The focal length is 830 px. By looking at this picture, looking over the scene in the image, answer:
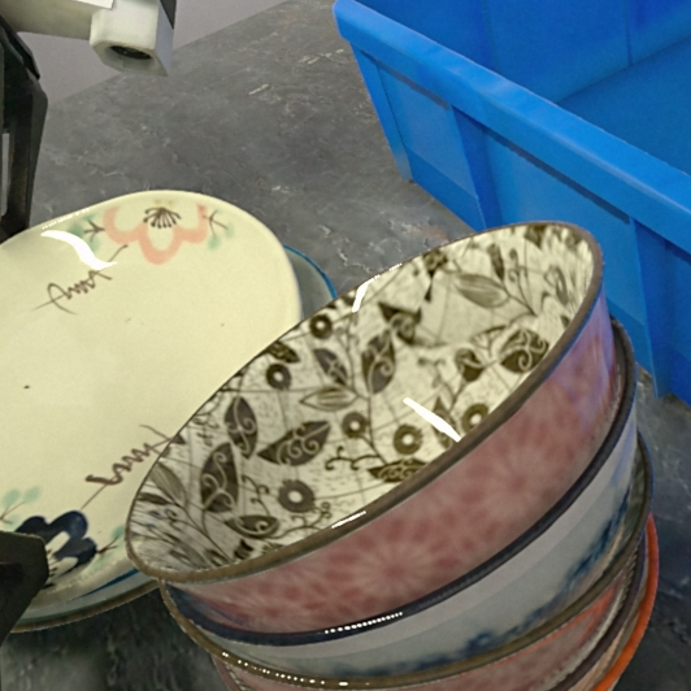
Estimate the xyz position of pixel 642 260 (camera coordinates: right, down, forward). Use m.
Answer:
(0.094, -0.026, 0.261)

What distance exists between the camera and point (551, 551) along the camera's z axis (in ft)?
0.465

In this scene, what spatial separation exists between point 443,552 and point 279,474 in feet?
0.309

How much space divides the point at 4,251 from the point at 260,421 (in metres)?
0.225

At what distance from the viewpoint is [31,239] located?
0.399 m

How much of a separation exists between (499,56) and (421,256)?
0.921 feet

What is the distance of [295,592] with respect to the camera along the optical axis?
0.454 ft

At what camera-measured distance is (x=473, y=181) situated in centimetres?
36.6

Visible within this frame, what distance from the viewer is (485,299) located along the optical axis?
0.215m

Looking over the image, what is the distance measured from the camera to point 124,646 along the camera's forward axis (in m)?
0.293

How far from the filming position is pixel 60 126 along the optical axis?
0.720 metres

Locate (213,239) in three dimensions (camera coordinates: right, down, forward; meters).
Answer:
(-0.055, -0.043, 0.367)

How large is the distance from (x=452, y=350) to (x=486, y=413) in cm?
2.0

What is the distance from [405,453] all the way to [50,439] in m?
0.172

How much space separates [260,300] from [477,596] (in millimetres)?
214

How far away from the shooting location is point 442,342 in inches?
8.93

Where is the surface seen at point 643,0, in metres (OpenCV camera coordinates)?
(0.169, -0.192, 0.481)

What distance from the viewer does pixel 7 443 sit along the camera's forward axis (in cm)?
34.2
